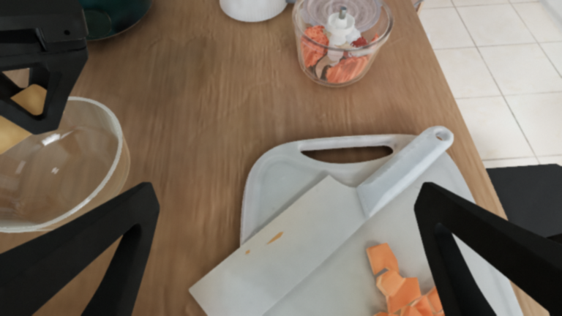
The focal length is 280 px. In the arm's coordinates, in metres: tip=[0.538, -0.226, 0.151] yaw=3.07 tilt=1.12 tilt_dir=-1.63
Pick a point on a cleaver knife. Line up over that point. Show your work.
Cleaver knife: pixel (252, 278)
Going straight down, the gripper lands at: (287, 253)
Gap right in the image ≈ -0.026 m
Gap up in the image ≈ -0.018 m
Image right, in the arm's axes = (cos(yaw), sin(yaw)) = (cos(3.07), sin(3.07)) = (-0.997, 0.072)
Image up, in the arm's axes = (-sin(yaw), cos(yaw)) = (-0.072, -0.997)
Move = gap right · image right + gap up · image up = -0.026 · (-0.997, 0.072) + (-0.018) · (-0.072, -0.997) = (0.027, 0.016) m
New position = tip + move = (0.538, -0.226) + (0.027, 0.016) = (0.565, -0.210) m
Length of the move = √(0.027² + 0.016²) = 0.031 m
Lined up to begin with (within 0.02 m)? 0.031 ≥ 0.02, so no
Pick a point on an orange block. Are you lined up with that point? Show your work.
Orange block: pixel (375, 256)
Going straight down, the gripper lands at: (287, 253)
Gap right in the image ≈ 0.069 m
Gap up in the image ≈ -0.002 m
Image right, in the arm's axes = (cos(yaw), sin(yaw)) = (cos(3.07), sin(3.07)) = (-0.997, 0.072)
Image up, in the arm's axes = (-sin(yaw), cos(yaw)) = (-0.072, -0.997)
Move = gap right · image right + gap up · image up = 0.069 · (-0.997, 0.072) + (-0.002) · (-0.072, -0.997) = (-0.069, 0.007) m
New position = tip + move = (0.538, -0.226) + (-0.069, 0.007) = (0.469, -0.219) m
Length of the move = √((-0.069)² + 0.007²) = 0.069 m
Lined up (within 0.02 m)? 0.069 ≥ 0.02, so no
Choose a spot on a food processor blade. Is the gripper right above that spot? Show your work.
Food processor blade: pixel (340, 26)
Going straight down, the gripper lands at: (287, 253)
Gap right in the image ≈ 0.057 m
Gap up in the image ≈ 0.219 m
Image right, in the arm's axes = (cos(yaw), sin(yaw)) = (cos(3.07), sin(3.07)) = (-0.997, 0.072)
Image up, in the arm's axes = (-sin(yaw), cos(yaw)) = (-0.072, -0.997)
Move = gap right · image right + gap up · image up = 0.057 · (-0.997, 0.072) + 0.219 · (-0.072, -0.997) = (-0.073, -0.214) m
New position = tip + move = (0.538, -0.226) + (-0.073, -0.214) = (0.465, -0.440) m
Length of the move = √((-0.073)² + (-0.214)²) = 0.226 m
Lined up (within 0.02 m)? 0.226 ≥ 0.02, so no
